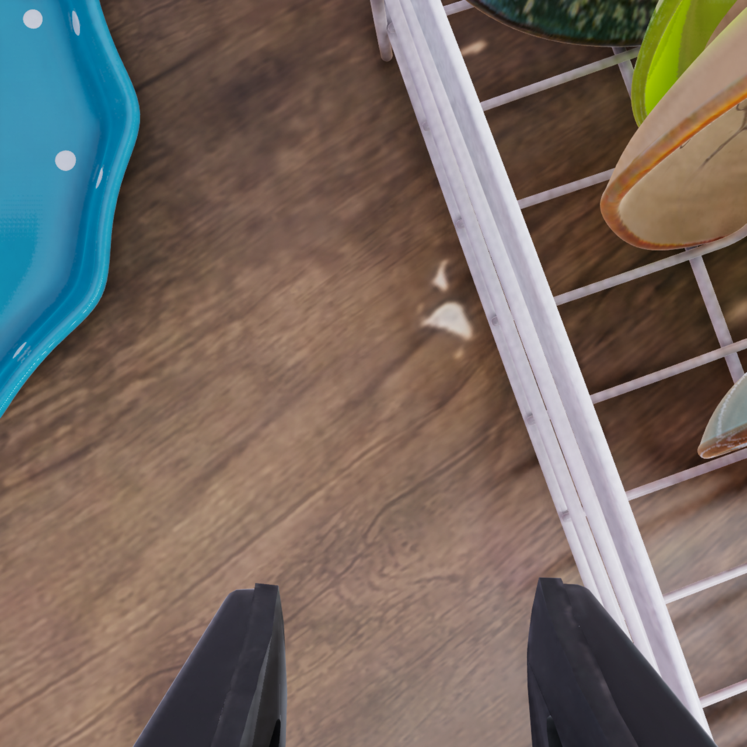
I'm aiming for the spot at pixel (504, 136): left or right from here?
right
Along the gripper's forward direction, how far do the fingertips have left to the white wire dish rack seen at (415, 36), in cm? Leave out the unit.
13.1
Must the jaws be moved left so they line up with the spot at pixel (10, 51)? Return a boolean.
true
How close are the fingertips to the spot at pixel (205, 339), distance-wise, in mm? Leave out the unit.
171
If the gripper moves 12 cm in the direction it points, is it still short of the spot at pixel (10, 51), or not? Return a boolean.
true
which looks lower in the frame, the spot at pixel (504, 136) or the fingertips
the fingertips
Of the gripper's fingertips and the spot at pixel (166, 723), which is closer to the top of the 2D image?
the gripper's fingertips
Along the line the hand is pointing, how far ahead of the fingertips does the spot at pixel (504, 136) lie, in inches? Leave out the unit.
7.8
